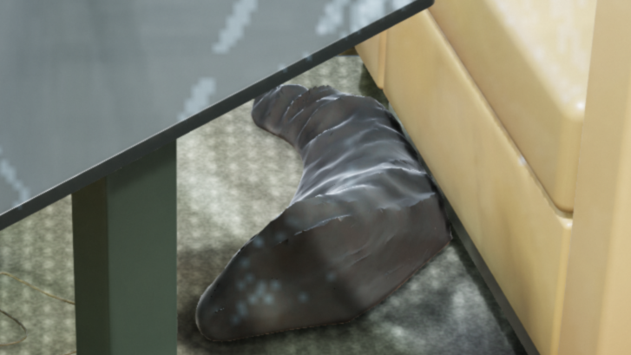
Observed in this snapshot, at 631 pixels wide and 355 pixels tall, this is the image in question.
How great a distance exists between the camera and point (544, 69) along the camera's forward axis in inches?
106.81

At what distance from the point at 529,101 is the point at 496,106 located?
4.12 inches

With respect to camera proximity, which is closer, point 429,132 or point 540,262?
point 540,262

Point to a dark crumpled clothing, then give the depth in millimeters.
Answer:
(320, 259), 3068 millimeters

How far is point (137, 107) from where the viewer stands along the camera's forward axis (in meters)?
2.140

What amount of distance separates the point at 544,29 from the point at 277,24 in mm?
585

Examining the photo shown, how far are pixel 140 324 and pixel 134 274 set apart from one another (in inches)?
2.34

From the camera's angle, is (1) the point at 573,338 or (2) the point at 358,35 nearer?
(2) the point at 358,35

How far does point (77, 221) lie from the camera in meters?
2.273

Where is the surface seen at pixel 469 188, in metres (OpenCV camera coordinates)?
(0.177, 0.013, 3.012)

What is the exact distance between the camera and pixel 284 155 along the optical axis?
131.94 inches

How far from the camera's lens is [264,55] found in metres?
2.204

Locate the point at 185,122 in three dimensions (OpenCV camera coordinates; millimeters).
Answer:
(-105, -44, 2130)

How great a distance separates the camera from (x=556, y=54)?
8.931 ft

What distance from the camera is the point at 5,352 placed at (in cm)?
302.7

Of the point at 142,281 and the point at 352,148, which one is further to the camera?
the point at 352,148

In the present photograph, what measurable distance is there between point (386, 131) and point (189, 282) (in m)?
0.334

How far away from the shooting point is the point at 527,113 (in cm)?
276.7
